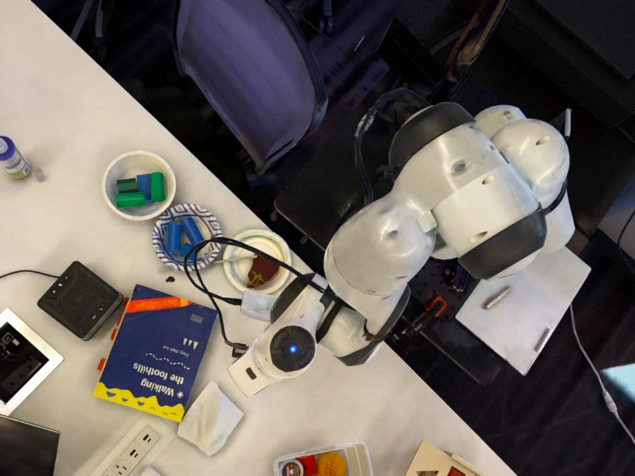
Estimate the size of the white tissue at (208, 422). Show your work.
Real span: about 11.6 cm
Opposite edges: (194, 444), (226, 396)
Apparent span = sqrt((226 - 194)^2 + (444 - 396)^2) = 58 px
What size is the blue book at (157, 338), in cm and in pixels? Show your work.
Real span: about 24.0 cm
Opposite edges: (134, 408), (172, 295)
Apparent span = sqrt((172 - 134)^2 + (408 - 295)^2) = 119 px
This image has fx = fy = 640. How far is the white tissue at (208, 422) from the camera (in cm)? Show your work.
Depth = focal length * real span / apparent span = 640 * 11.6 / 58 = 128.0 cm
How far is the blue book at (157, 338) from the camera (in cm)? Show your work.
Depth = focal length * real span / apparent span = 640 * 24.0 / 119 = 129.1 cm
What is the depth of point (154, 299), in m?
1.34
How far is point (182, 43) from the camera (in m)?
1.59
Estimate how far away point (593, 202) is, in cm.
148.4
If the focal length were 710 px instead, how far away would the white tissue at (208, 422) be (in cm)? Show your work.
Depth = focal length * real span / apparent span = 710 * 11.6 / 58 = 142.0 cm
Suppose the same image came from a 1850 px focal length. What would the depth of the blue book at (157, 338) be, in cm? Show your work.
Depth = focal length * real span / apparent span = 1850 * 24.0 / 119 = 373.1 cm
